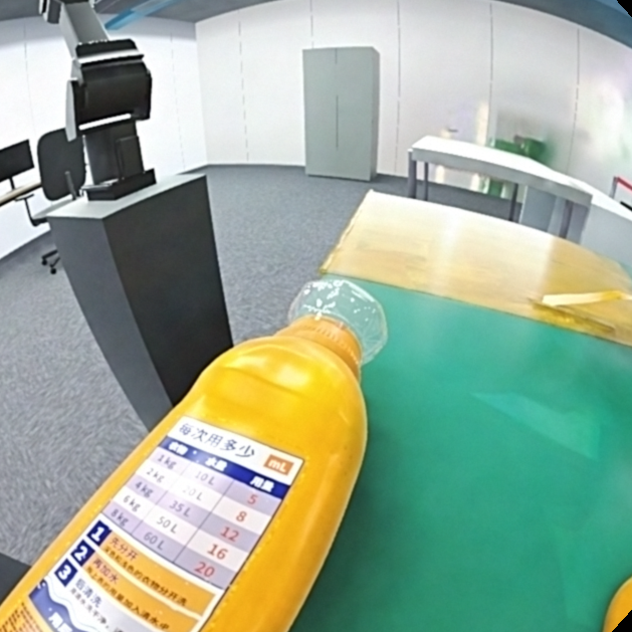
> At what distance from the camera does the yellow sheet at pixel <536, 267> appear? A rough figure will do. Answer in a sentence.
The yellow sheet at pixel <536, 267> appears at a camera distance of 36cm.
> At what distance from the camera does the orange bottle at pixel <275, 414> appear? A rough figure will do. Answer in a sentence.
The orange bottle at pixel <275, 414> appears at a camera distance of 11cm.
> At what distance from the camera does the point at <419, 520> appear? A rough figure will do. Answer in a sentence.
The point at <419, 520> appears at a camera distance of 13cm.
> At what distance from the camera does the point at <67, 84> appear? A rough figure will do. Answer in a sentence.
The point at <67, 84> appears at a camera distance of 16cm.
